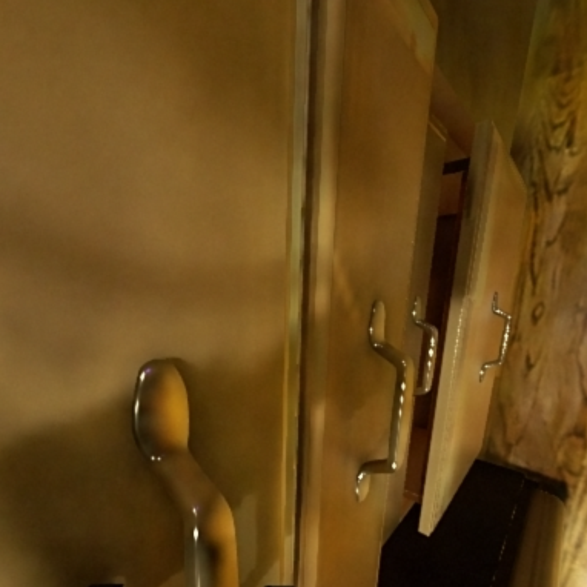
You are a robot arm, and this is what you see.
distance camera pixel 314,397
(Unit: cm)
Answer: 14.8cm
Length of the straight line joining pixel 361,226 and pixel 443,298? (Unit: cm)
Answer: 53.0cm
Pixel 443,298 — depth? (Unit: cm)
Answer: 64.3cm
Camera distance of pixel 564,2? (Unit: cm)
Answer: 70.1cm
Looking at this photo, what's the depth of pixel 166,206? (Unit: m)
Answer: 0.079m
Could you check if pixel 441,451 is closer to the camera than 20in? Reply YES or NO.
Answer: YES
